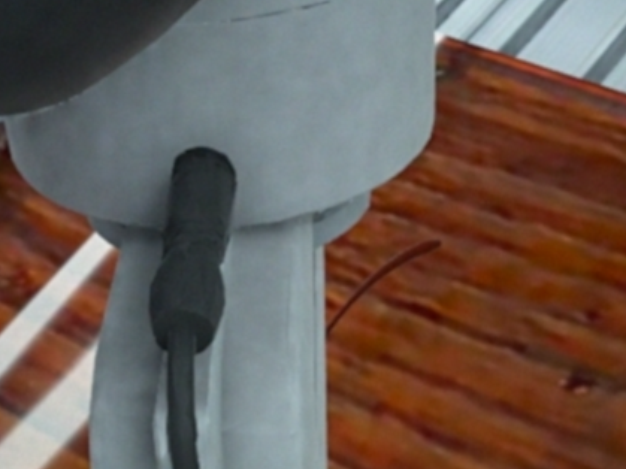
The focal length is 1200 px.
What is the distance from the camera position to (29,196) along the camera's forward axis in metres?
0.495

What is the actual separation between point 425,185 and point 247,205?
275 millimetres

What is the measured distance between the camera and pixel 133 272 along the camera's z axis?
0.686 feet

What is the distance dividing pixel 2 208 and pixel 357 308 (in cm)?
15.5

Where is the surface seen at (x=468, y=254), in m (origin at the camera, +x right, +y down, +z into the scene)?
(0.059, 0.008, 0.457)

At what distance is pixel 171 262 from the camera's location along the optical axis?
0.180 metres

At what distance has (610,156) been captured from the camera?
48.4 cm

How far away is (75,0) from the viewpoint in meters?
0.116

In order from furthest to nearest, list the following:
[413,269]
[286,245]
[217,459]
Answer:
[413,269] > [286,245] > [217,459]

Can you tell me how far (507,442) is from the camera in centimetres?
40.1

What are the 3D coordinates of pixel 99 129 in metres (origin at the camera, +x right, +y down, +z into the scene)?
(-0.037, -0.018, 0.210)

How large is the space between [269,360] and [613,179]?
0.317 m

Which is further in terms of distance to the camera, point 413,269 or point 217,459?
point 413,269

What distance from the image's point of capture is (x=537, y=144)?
1.617 ft

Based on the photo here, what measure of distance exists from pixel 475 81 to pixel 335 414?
0.583ft

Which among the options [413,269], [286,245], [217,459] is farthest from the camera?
[413,269]

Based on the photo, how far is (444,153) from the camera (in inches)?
19.48

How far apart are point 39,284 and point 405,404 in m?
0.154

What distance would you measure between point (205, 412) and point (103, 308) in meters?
0.298

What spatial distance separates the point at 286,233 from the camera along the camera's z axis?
21.8 centimetres

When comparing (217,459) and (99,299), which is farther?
(99,299)

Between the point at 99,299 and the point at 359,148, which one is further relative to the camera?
the point at 99,299

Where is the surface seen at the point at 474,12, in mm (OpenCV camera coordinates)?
(73, -101, 555)
